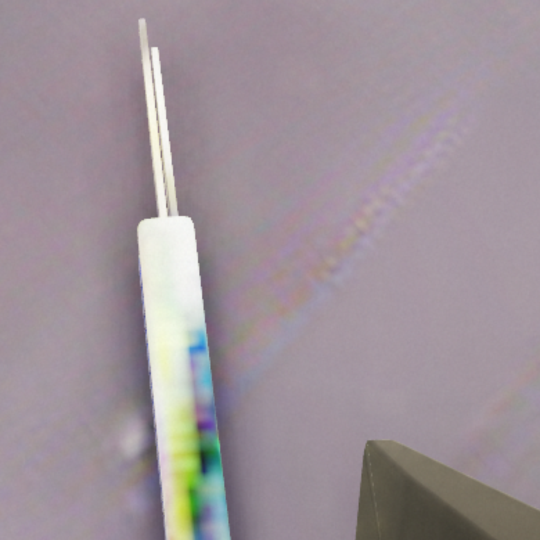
1. Could you tell me how far to the left or right point 162,348 is from the fingers?
My estimate is 0.7 cm to the right.
2. What lateral offset do the fingertips have to make up to be aligned with point 176,429?
0.9 cm to the right, more or less.
3. How far does the camera sit from point 176,429?
Approximately 17.4 cm.
